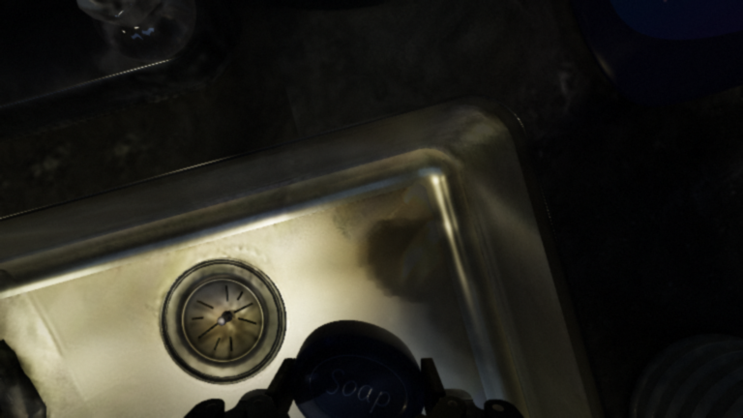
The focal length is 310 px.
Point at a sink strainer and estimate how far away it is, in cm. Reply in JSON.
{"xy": [225, 314], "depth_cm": 31.4}
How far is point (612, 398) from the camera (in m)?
0.160
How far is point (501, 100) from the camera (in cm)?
16.0
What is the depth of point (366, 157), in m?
0.265
